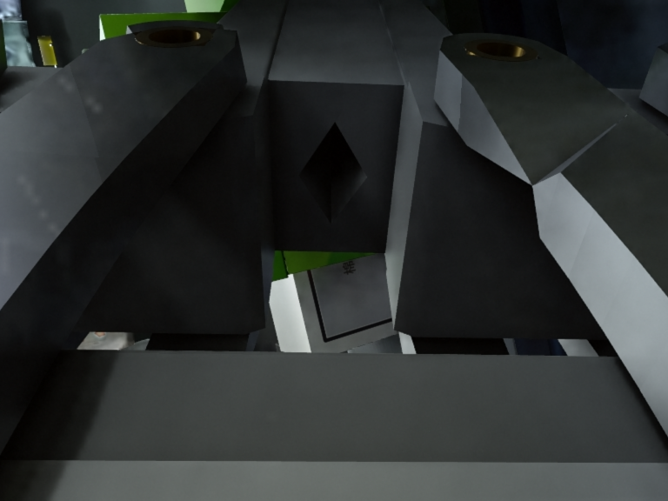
Between the spot at <604, 37> and the spot at <652, 169>, how far is it? Report lengths in inches. Answer in a sentence.

That's roughly 14.2 inches.

How far does the spot at <331, 36> lie from the point of view of this shot? Report lengths in inches. Answer in a sentence.

It's 2.6 inches away.

What's the camera's distance to the spot at <370, 208>? Report lengths in inches. Tell me briefly.

Maybe 2.4 inches.

Has the spot at <604, 37> got more than 7 inches of space between it and the camera? (Y/N)

Y

